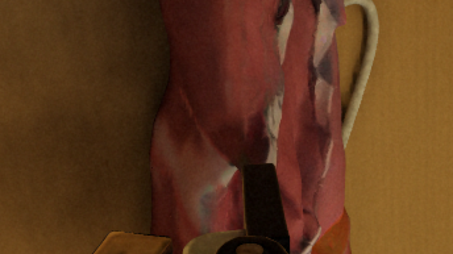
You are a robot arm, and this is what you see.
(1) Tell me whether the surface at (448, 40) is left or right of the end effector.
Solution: right
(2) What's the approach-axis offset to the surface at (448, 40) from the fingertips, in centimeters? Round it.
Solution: 22 centimeters
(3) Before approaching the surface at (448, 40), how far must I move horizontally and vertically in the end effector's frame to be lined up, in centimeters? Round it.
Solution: right by 8 centimeters, then down by 2 centimeters
